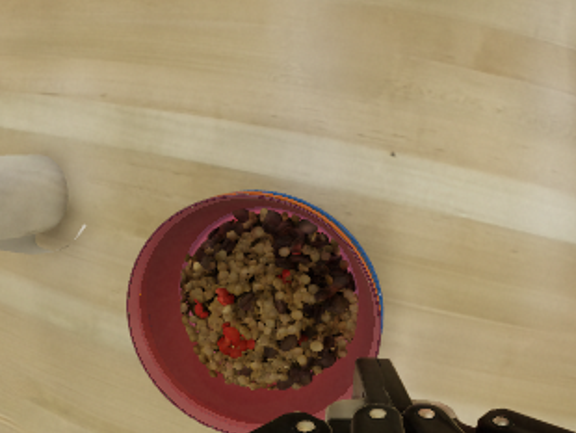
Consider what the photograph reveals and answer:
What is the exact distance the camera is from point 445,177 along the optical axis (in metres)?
0.251

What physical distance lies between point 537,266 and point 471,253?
0.130ft

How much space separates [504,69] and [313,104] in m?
0.106

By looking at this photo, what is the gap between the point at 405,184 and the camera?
0.256m

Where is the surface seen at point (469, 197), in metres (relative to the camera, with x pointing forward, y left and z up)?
(0.250, -0.096, 0.010)

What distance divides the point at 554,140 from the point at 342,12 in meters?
0.134

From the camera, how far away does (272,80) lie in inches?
10.43

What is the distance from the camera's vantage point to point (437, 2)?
0.241 m

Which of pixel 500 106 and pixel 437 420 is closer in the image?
pixel 437 420

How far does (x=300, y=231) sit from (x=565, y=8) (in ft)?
0.631

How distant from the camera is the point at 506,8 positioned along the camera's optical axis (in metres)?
0.233

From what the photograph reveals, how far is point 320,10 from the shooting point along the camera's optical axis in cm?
25.5

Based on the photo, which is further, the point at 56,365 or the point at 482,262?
the point at 56,365

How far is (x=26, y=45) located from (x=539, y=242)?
351mm

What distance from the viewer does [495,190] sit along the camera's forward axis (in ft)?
0.808

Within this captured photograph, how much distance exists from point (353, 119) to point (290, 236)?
0.239 feet

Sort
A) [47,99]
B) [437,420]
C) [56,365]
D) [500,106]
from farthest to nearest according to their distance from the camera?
[56,365]
[47,99]
[500,106]
[437,420]

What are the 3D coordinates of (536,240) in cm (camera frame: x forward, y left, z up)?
(24.4, -13.5, -1.3)

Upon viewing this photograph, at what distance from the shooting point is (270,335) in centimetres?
24.5

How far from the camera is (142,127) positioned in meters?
0.284

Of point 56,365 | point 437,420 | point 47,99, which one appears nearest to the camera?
point 437,420

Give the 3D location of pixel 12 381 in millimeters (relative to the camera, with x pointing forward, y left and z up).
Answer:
(334, 220, -132)
